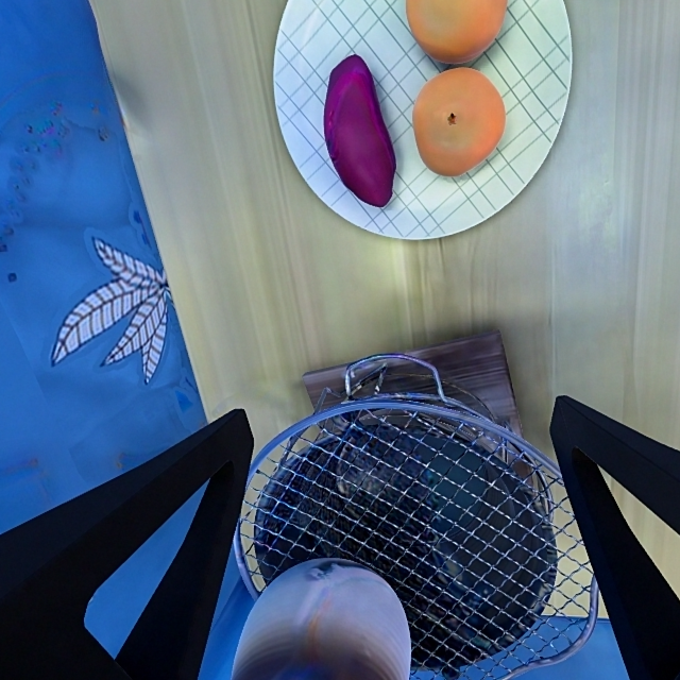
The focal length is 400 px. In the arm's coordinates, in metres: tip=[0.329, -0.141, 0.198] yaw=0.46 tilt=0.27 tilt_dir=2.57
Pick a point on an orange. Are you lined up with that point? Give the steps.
Orange: pixel (453, 138)
Spot straight below the gripper: (439, 273)
Error right in the image ≈ 0.013 m
Error up in the image ≈ 0.110 m
Image right, in the arm's axes = (cos(yaw), sin(yaw)) = (cos(0.46), sin(0.46)) = (0.896, 0.444)
Image up, in the arm's axes = (-sin(yaw), cos(yaw)) = (-0.444, 0.896)
Move = error right × image right + error up × image up = 0.013 × (0.896, 0.444) + 0.110 × (-0.444, 0.896) = (-0.037, 0.104) m
Goal = tip + move = (0.329, -0.141) + (-0.037, 0.104) = (0.292, -0.037) m
Length of the move = √((-0.037)² + 0.104²) = 0.110 m
Lined up (within 0.02 m)? 0.110 ≥ 0.02, so no
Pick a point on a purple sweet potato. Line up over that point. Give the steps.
Purple sweet potato: pixel (351, 115)
Spot straight below the gripper: (439, 273)
Error right in the image ≈ -0.067 m
Error up in the image ≈ 0.133 m
Image right, in the arm's axes = (cos(yaw), sin(yaw)) = (cos(0.46), sin(0.46)) = (0.896, 0.444)
Image up, in the arm's axes = (-sin(yaw), cos(yaw)) = (-0.444, 0.896)
Move = error right × image right + error up × image up = -0.067 × (0.896, 0.444) + 0.133 × (-0.444, 0.896) = (-0.119, 0.089) m
Goal = tip + move = (0.329, -0.141) + (-0.119, 0.089) = (0.210, -0.052) m
Length of the move = √((-0.119)² + 0.089²) = 0.149 m
Lined up already (within 0.02 m)? 0.149 ≥ 0.02, so no
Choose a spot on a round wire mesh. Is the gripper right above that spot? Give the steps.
Round wire mesh: pixel (243, 571)
Spot straight below the gripper: (439, 273)
Error right in the image ≈ -0.144 m
Error up in the image ≈ -0.198 m
Image right, in the arm's axes = (cos(yaw), sin(yaw)) = (cos(0.46), sin(0.46)) = (0.896, 0.444)
Image up, in the arm's axes = (-sin(yaw), cos(yaw)) = (-0.444, 0.896)
Move = error right × image right + error up × image up = -0.144 × (0.896, 0.444) + (-0.198) × (-0.444, 0.896) = (-0.041, -0.241) m
Goal = tip + move = (0.329, -0.141) + (-0.041, -0.241) = (0.288, -0.382) m
Length of the move = √((-0.041)² + (-0.241)²) = 0.244 m
Lined up (within 0.02 m)? 0.244 ≥ 0.02, so no
